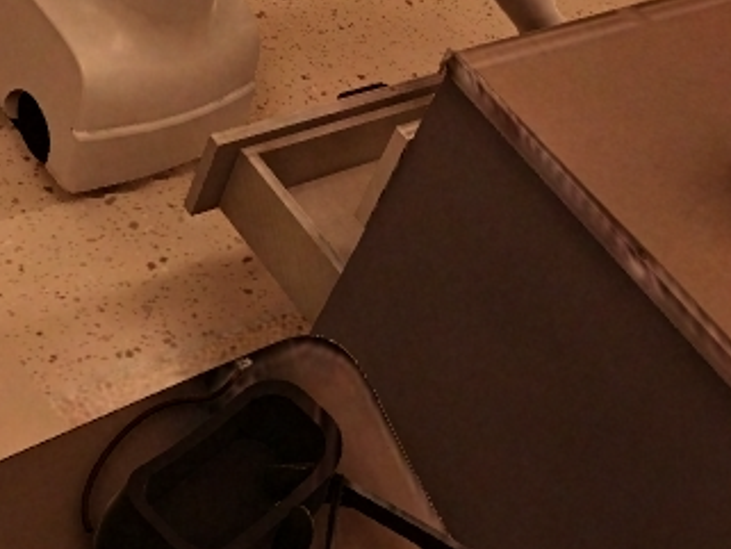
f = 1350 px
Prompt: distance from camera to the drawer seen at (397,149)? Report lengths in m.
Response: about 1.4 meters

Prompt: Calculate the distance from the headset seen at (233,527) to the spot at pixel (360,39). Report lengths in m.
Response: about 1.9 meters

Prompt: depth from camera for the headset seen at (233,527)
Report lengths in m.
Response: about 0.9 meters

